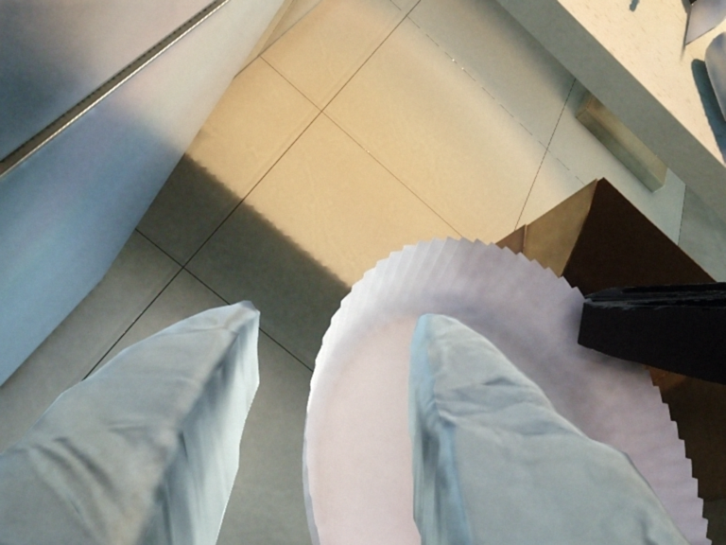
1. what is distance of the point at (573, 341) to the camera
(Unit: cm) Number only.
17.4
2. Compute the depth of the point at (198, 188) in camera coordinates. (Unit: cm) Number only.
137.3
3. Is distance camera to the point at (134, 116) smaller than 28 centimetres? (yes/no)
no
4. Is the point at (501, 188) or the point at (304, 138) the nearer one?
point at (304, 138)
